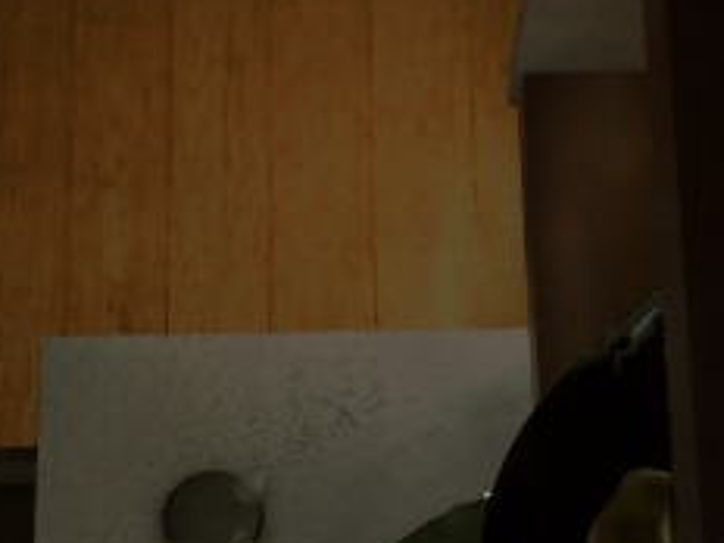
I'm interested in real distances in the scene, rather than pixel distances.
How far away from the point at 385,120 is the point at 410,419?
113.2cm

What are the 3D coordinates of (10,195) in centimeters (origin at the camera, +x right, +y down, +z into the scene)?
(-47.6, -10.4, 241.6)

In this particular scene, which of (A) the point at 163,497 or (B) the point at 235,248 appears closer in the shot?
(A) the point at 163,497

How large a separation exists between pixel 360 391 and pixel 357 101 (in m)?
1.135

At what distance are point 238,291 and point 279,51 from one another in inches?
13.98

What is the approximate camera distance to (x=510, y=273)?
2.383 meters

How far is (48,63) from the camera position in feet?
8.145

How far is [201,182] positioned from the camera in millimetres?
2424

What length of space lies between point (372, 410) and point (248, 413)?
0.316 ft

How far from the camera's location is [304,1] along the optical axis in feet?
8.259

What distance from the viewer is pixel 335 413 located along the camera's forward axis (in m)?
1.372

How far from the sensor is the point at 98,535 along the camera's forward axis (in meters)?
1.338

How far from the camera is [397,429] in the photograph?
53.89 inches

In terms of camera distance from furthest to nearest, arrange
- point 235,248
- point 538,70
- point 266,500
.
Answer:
point 235,248 → point 266,500 → point 538,70

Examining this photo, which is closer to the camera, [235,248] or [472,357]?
[472,357]

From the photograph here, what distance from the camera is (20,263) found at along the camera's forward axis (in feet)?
7.815

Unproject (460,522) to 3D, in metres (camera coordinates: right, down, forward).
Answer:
(0.062, 0.157, 1.115)
